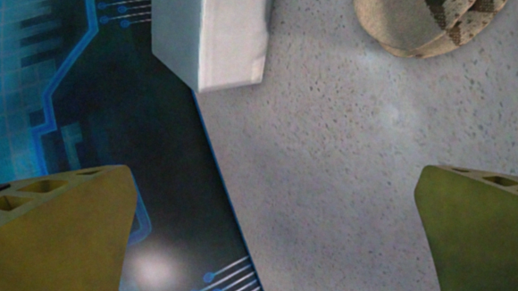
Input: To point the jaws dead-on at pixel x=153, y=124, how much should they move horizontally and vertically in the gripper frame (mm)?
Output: 166 millimetres to the left; 130 millimetres down
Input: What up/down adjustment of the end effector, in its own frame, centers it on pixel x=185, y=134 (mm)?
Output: 156 millimetres down
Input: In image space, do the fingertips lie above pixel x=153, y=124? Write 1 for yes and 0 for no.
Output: 0
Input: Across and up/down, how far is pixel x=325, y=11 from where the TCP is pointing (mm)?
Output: 57 millimetres to the right; 53 millimetres up
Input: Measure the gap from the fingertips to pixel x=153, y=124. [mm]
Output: ~398 millimetres
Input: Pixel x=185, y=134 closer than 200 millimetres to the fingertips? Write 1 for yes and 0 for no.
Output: 0
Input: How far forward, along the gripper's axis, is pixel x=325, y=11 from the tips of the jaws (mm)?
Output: ~164 millimetres
